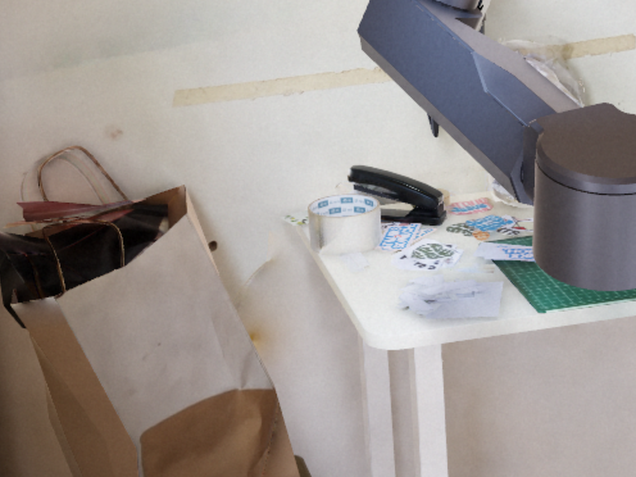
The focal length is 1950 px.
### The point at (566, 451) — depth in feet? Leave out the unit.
8.2

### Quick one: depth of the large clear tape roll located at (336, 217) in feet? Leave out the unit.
7.1

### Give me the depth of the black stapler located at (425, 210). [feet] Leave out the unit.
7.4

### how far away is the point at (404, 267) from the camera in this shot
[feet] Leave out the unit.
7.0

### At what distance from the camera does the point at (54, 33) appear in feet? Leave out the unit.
7.2

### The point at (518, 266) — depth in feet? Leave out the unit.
6.9

